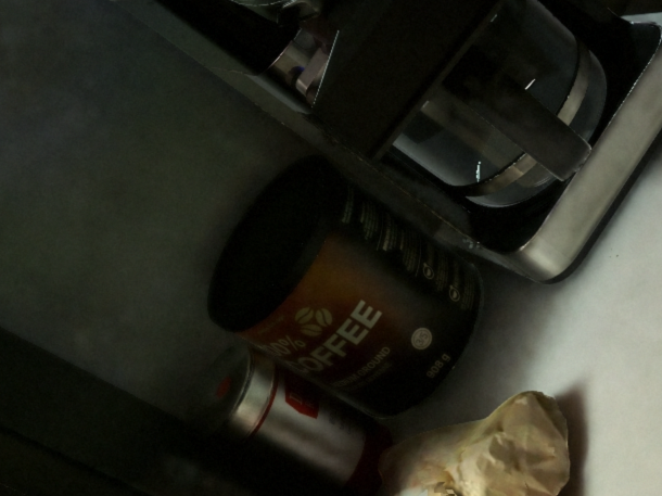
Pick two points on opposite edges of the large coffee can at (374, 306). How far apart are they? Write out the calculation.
Physical span ≈ 14.7 cm
Edge pixels: (323, 386), (424, 230)
Span in pixels = √((424 − 323)² + (386 − 230)²) = 186 px
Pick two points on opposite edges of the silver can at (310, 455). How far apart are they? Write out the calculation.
Physical span ≈ 8.4 cm
Edge pixels: (289, 494), (341, 399)
Span in pixels = √((341 − 289)² + (494 − 399)²) = 108 px
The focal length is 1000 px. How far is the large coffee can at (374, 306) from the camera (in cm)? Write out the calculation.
Distance from the camera = focal length × physical span / span in pixels = 1000 × 14.7 / 186 = 79.0 cm
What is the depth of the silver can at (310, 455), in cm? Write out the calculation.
Distance from the camera = focal length × physical span / span in pixels = 1000 × 8.4 / 108 = 77.8 cm
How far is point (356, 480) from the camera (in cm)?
77.0
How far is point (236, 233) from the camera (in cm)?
84.4
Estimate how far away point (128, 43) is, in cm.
83.7
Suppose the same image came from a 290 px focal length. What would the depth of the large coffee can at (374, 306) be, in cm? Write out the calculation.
Distance from the camera = focal length × physical span / span in pixels = 290 × 14.7 / 186 = 22.9 cm
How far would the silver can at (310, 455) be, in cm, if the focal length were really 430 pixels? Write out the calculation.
Distance from the camera = focal length × physical span / span in pixels = 430 × 8.4 / 108 = 33.4 cm
